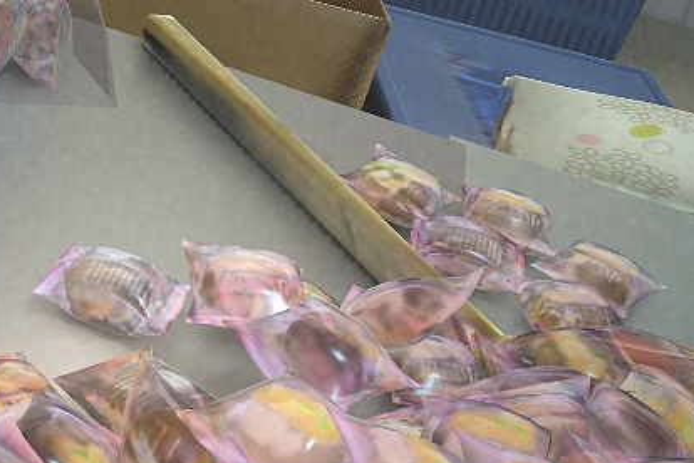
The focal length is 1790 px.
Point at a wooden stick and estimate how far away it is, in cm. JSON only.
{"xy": [324, 185], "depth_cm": 125.3}
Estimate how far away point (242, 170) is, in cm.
130.0
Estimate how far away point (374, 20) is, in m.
1.69
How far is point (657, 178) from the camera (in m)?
1.96
